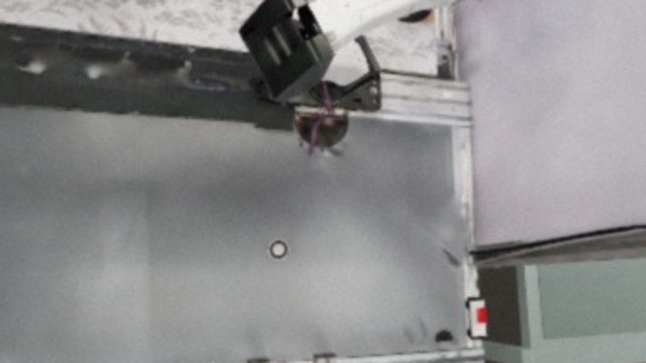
pixel x=365, y=276 range from camera (m) = 1.000
pixel x=201, y=308 ↔ pixel x=365, y=276 distance (m) = 0.264
distance camera to pixel x=177, y=268 (m) = 0.926
camera range to pixel x=332, y=116 (m) = 1.052
